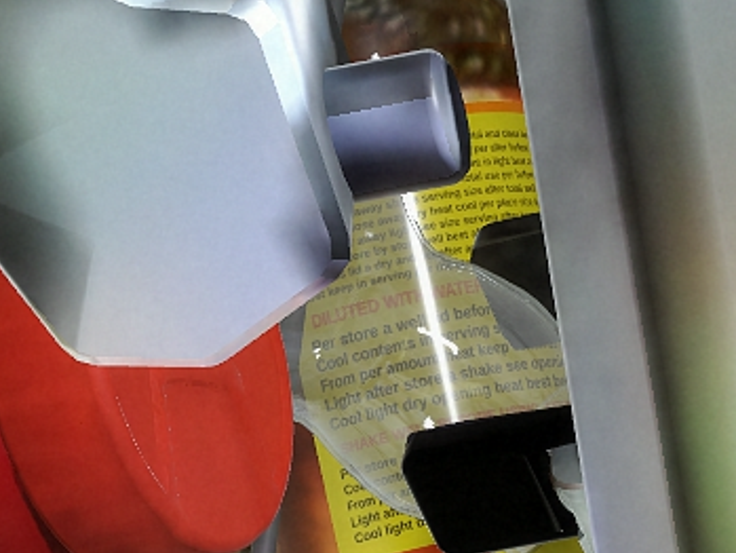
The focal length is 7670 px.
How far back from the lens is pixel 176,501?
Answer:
112.9 centimeters
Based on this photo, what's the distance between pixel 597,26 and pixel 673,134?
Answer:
1.0 centimeters
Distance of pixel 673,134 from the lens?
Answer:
52.6 centimeters
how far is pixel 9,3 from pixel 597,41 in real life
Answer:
4.1 centimeters
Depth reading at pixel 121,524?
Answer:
112.9 centimeters
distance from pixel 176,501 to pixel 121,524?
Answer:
0.9 centimeters
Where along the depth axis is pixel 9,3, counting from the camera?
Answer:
53.6 centimeters
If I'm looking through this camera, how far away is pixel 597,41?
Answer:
53.1 centimeters
